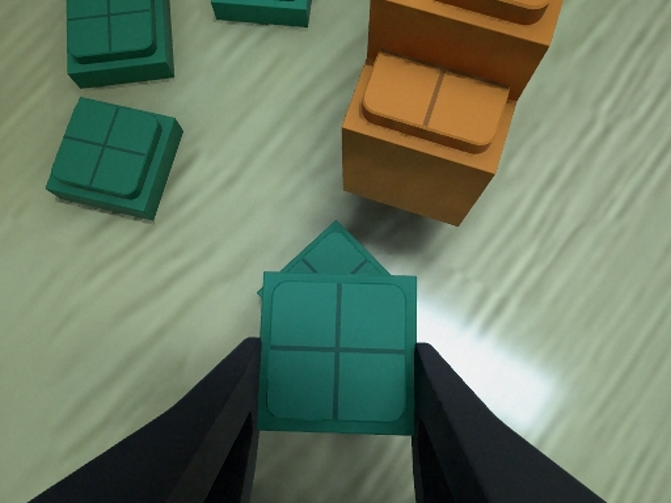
the green square plate at (x=368, y=322) distance from lens (millimetres):
112
lens-to-spot at pixel (x=528, y=470) distance (millimetres):
69
camera depth of the spot at pixel (x=602, y=321) (millimetres):
172
range to the spot at pixel (x=185, y=197) (millimetres):
184
